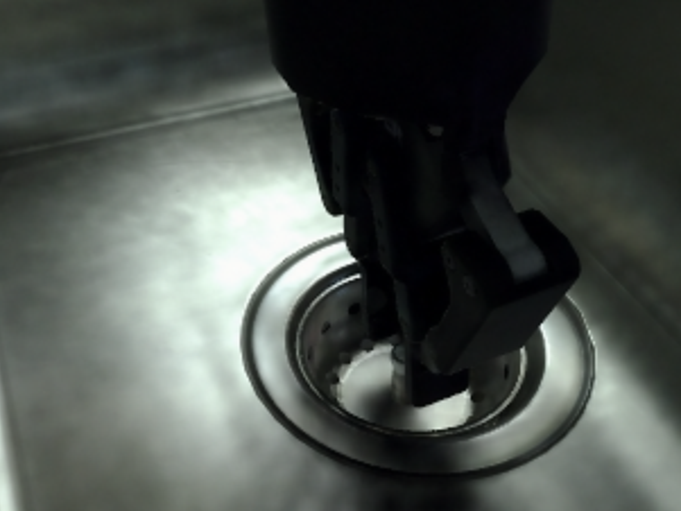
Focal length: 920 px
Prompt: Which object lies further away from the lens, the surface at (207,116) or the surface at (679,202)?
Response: the surface at (207,116)

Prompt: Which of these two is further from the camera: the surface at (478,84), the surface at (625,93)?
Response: the surface at (625,93)

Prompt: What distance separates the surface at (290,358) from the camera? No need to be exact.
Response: approx. 32 cm

